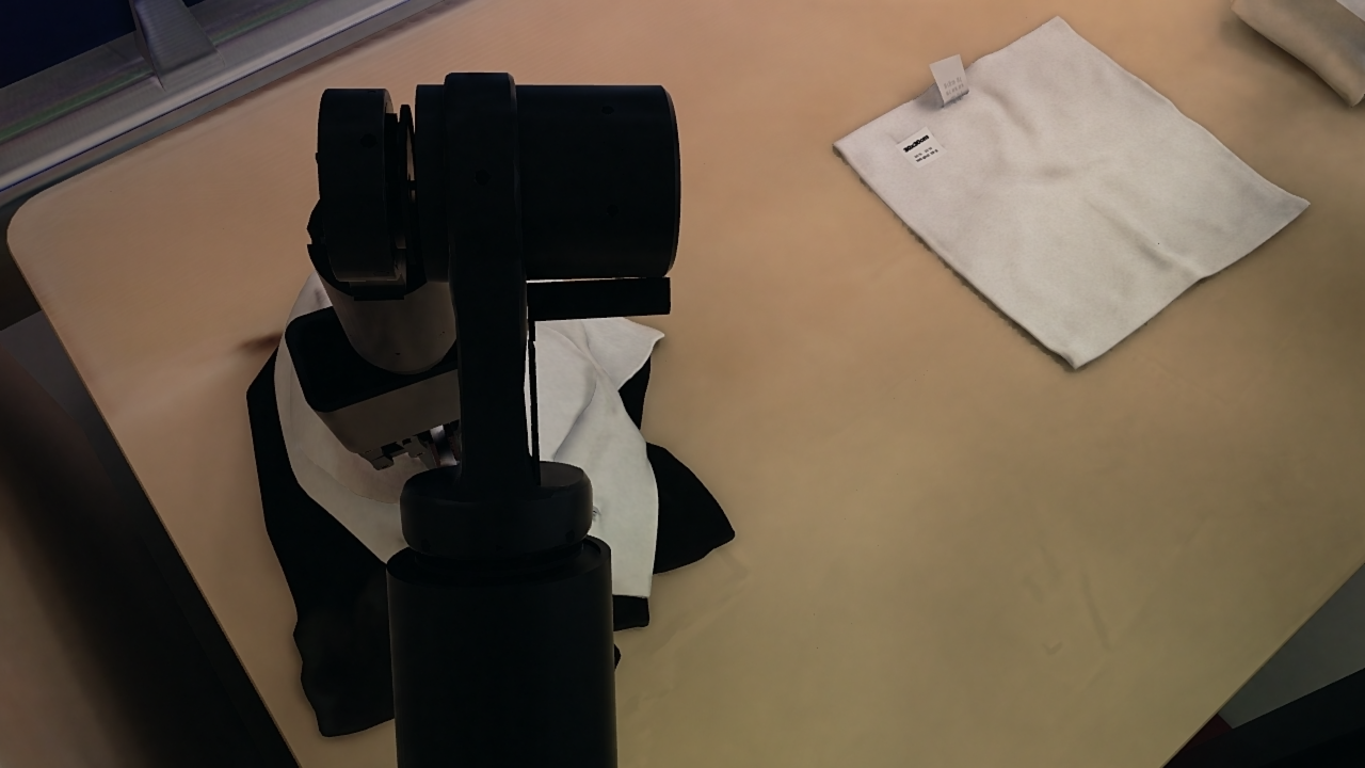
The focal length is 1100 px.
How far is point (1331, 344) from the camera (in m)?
0.929
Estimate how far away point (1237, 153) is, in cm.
103.1
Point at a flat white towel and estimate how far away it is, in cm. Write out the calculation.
Pixel: (1056, 203)
Edges: (934, 63), (1189, 286)
Apparent size = √((1189 − 934)² + (286 − 63)²) = 339 px
True size ≈ 30.6 cm
Depth = focal length × true size / apparent size = 1100 × 30.6 / 339 = 99.3 cm
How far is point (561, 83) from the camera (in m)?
1.042
